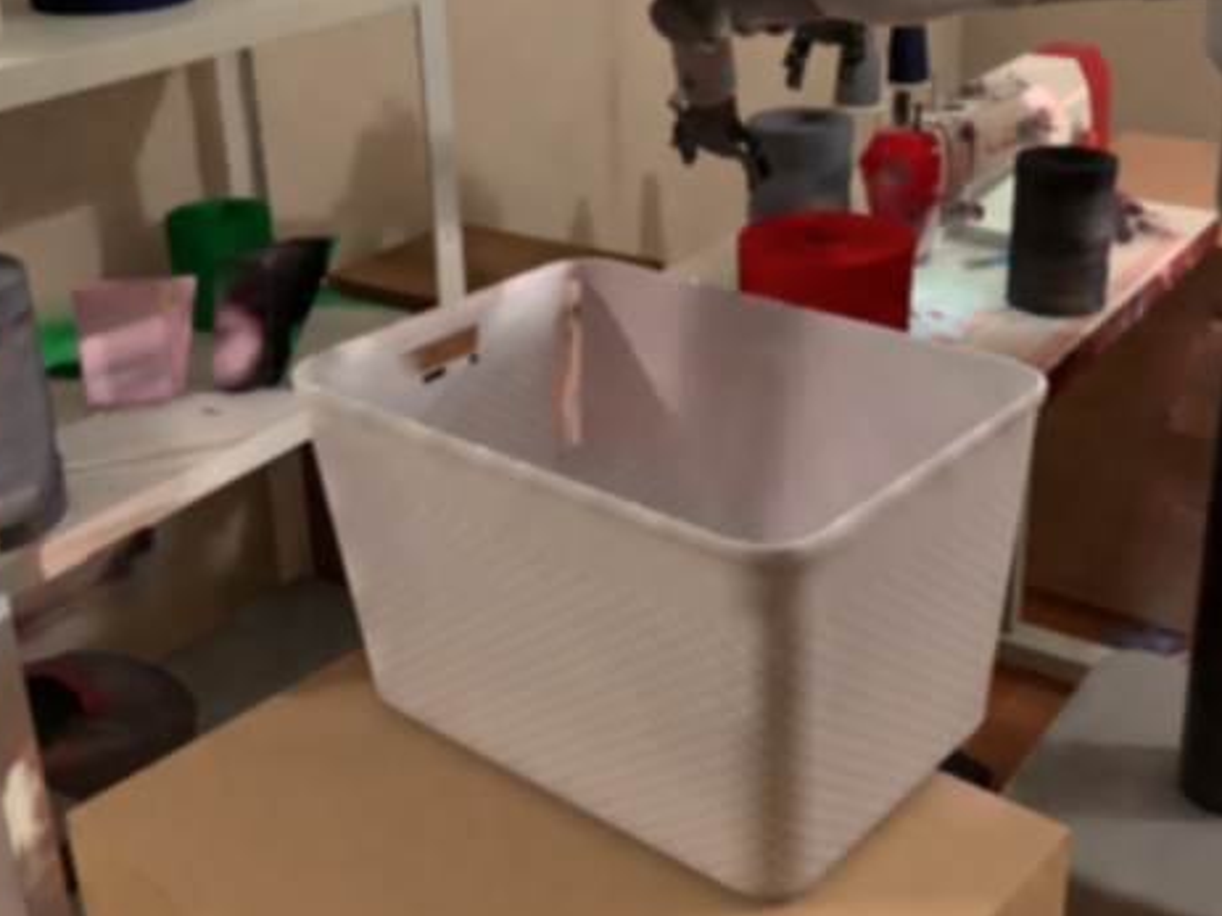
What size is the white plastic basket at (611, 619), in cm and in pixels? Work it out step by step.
Real span ~ 52.2 cm
Edges: (324, 488), (994, 654)
Apparent span = sqrt((994 - 324)**2 + (654 - 488)**2) = 690 px
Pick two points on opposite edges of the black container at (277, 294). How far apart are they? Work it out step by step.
Real span ~ 14.5 cm
Edges: (277, 242), (277, 382)
Apparent span = 382 - 242 = 140 px
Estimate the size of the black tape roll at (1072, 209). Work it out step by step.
Real span ~ 20.0 cm
Edges: (1055, 319), (1067, 145)
Apparent span = sqrt((1067 - 1055)**2 + (319 - 145)**2) = 174 px
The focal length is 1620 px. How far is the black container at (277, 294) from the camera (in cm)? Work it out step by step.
Depth = focal length * real span / apparent span = 1620 * 14.5 / 140 = 167.8 cm
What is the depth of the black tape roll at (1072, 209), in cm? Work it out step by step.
Depth = focal length * real span / apparent span = 1620 * 20.0 / 174 = 186.2 cm
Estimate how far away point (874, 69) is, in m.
2.257
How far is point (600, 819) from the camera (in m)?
1.185
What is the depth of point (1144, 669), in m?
2.097
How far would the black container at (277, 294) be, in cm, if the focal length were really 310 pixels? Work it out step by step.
Depth = focal length * real span / apparent span = 310 * 14.5 / 140 = 32.1 cm
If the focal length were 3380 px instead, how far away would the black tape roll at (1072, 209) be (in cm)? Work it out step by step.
Depth = focal length * real span / apparent span = 3380 * 20.0 / 174 = 388.5 cm
